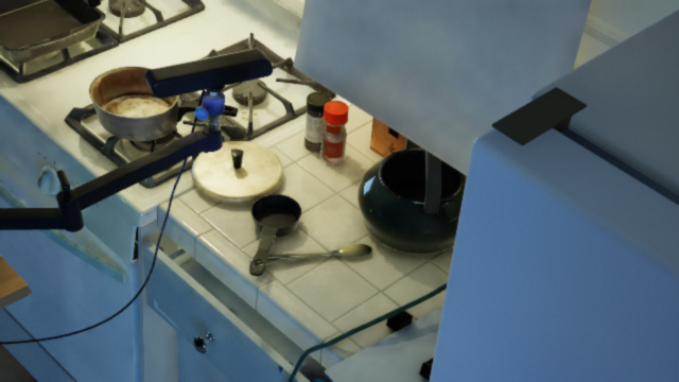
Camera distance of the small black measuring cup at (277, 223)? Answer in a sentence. From the look of it, the small black measuring cup at (277, 223) is 2.06 m from the camera.
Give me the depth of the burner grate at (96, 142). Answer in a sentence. The burner grate at (96, 142) lies at roughly 2.19 m from the camera.
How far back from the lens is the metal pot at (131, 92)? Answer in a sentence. The metal pot at (131, 92) lies at roughly 2.27 m from the camera.
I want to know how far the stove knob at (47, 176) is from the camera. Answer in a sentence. From the viewpoint of this photo, the stove knob at (47, 176) is 2.21 m away.
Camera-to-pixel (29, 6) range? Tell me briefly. The camera sees pixel (29, 6) at a depth of 2.49 m.
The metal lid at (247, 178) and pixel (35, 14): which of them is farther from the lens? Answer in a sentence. Looking at the metal lid at (247, 178) and pixel (35, 14), the one further back is pixel (35, 14).
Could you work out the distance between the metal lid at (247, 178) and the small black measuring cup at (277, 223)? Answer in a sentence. The 3D distance between the metal lid at (247, 178) and the small black measuring cup at (277, 223) comes to 0.11 m.
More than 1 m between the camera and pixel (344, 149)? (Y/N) Y
